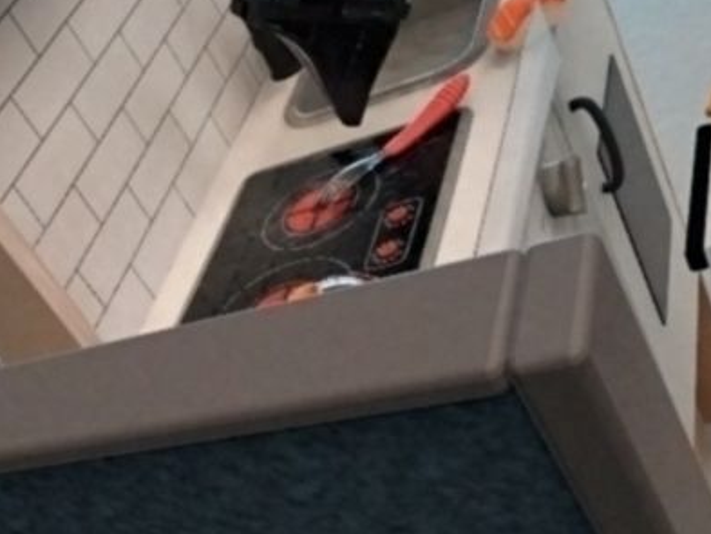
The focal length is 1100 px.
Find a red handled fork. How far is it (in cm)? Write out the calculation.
Position in the image: (445, 96)
Endpoints: (323, 202), (470, 80)
Apparent size = √((470 - 323)² + (202 - 80)²) = 191 px
Actual size ≈ 13.5 cm
Distance from the camera = focal length × actual size / apparent size = 1100 × 13.5 / 191 = 77.7 cm
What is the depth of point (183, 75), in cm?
91.4
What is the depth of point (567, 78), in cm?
86.2
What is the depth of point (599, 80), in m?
0.952
